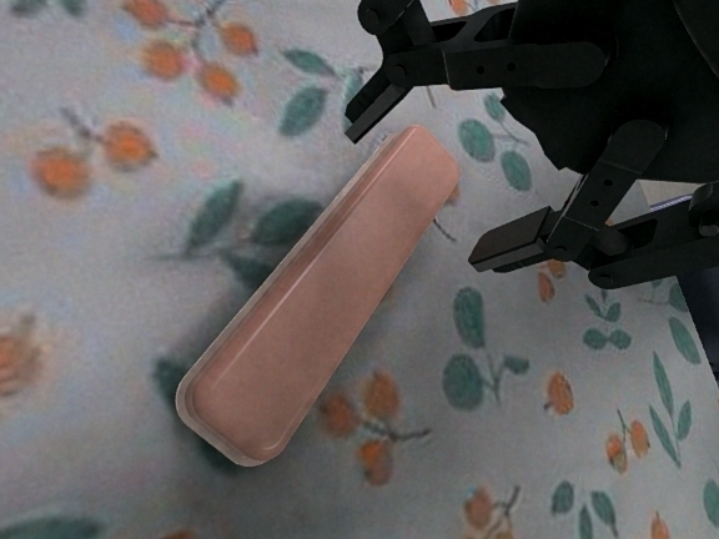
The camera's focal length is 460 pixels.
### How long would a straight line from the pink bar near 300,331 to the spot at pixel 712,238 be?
14.3 centimetres

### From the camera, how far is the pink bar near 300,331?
19.0 centimetres

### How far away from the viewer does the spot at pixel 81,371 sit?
16.8 centimetres

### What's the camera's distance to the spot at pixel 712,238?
14.8 centimetres

